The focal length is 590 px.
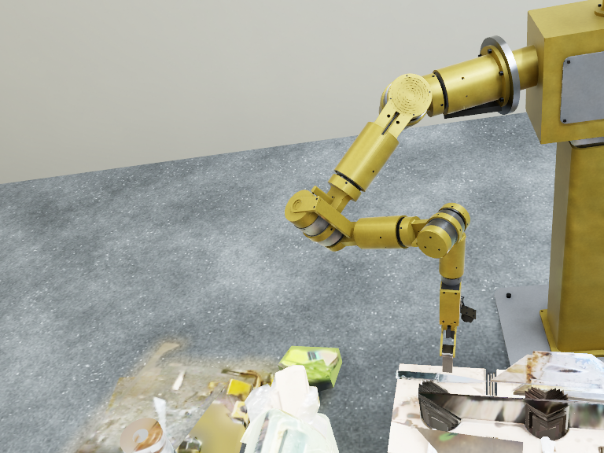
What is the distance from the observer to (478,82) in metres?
1.263

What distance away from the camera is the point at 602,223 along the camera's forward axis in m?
1.458

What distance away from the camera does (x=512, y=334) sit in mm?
1861

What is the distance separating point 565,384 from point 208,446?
1017mm

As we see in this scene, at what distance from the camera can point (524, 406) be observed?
3.938ft

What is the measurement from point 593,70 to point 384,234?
22.05 inches

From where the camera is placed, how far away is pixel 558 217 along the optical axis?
1.559 metres

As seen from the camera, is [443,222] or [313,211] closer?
[443,222]

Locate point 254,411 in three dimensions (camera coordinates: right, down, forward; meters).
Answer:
(-0.127, 0.493, 1.561)

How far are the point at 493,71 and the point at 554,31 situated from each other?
0.138 metres

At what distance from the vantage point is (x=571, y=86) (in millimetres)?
1242

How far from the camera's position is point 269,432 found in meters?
1.347

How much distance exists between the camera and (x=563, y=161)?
56.85 inches

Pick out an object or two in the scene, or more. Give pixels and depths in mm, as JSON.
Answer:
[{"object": "rusty metal sheet", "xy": [563, 372], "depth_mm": 1300}]

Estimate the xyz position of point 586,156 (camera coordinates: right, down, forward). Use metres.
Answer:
(0.654, -0.160, 1.348)

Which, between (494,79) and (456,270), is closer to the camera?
(456,270)

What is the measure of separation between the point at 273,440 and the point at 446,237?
634 millimetres

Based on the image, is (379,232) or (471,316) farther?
(471,316)
